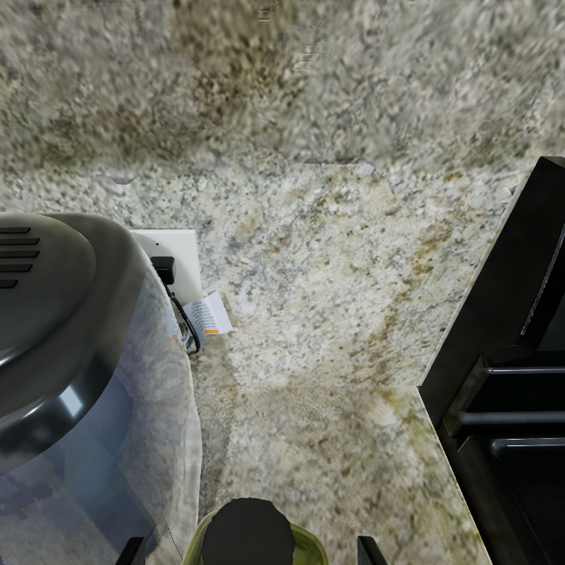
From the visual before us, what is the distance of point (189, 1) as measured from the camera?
237 mm

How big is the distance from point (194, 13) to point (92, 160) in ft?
0.453

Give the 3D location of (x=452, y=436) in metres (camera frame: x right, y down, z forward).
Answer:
(0.207, 0.190, 0.448)

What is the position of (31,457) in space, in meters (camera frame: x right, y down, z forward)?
(-0.108, 0.076, 0.141)

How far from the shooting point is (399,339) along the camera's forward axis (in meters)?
0.467

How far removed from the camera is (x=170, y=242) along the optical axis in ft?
1.122

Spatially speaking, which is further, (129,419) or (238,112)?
(238,112)

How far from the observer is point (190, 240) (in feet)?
1.124

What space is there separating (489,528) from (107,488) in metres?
0.397

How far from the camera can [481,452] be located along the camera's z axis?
0.399 metres

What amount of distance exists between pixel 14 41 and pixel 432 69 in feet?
0.985

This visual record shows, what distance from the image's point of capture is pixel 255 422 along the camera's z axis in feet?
1.538

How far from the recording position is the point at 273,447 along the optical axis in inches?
17.46

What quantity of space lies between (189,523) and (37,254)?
0.892 feet

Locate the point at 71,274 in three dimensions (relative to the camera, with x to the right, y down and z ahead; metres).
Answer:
(-0.121, -0.005, 0.193)

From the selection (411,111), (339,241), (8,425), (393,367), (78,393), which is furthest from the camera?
(393,367)

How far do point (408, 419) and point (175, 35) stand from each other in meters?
0.498

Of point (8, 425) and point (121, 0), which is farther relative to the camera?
point (121, 0)

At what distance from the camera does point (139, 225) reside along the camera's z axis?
334mm

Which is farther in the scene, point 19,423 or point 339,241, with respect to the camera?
point 339,241

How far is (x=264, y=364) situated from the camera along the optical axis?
0.480 meters

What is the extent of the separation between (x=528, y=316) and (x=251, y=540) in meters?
0.313

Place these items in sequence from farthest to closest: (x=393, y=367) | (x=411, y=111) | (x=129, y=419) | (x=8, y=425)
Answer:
(x=393, y=367)
(x=411, y=111)
(x=129, y=419)
(x=8, y=425)
